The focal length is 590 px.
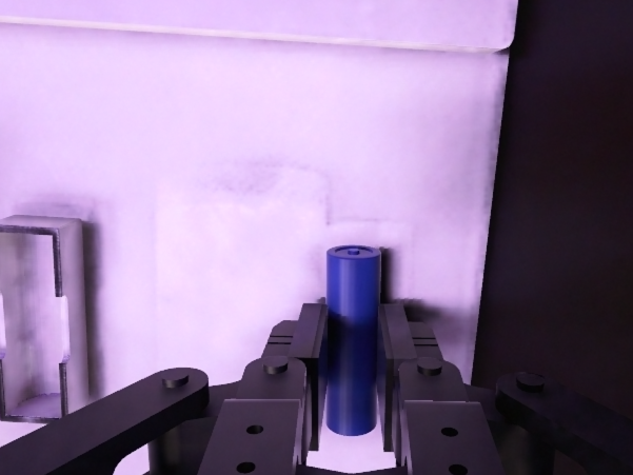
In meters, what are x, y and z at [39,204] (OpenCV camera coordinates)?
(-0.075, -0.009, 0.163)

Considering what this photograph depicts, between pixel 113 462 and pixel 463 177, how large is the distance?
0.106m

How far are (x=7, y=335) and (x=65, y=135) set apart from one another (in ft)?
0.183

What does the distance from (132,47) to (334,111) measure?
5.4 cm

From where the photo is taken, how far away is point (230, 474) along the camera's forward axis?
0.076 metres

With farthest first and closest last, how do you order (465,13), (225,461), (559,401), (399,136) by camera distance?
(399,136), (465,13), (559,401), (225,461)

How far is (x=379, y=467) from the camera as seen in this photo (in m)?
0.175

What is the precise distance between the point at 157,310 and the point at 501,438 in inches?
4.00

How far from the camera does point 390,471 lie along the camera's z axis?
0.286 feet

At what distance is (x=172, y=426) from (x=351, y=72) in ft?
0.310

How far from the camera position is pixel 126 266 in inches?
6.53

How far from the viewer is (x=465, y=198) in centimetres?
15.5

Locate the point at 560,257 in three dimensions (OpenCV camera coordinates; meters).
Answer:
(0.070, 0.006, 0.164)

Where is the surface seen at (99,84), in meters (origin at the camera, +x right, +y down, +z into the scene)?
(-0.056, -0.039, 0.155)

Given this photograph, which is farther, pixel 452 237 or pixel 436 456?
pixel 452 237

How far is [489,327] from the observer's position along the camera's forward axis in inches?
6.70

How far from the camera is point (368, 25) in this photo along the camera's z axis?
13.4 cm

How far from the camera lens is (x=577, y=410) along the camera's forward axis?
3.90 inches

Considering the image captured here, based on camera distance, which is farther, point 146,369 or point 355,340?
point 146,369

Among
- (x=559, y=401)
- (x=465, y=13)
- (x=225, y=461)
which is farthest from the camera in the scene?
(x=465, y=13)

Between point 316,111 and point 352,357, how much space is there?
6.5cm

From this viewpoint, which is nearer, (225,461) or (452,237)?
(225,461)

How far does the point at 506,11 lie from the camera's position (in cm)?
13.2
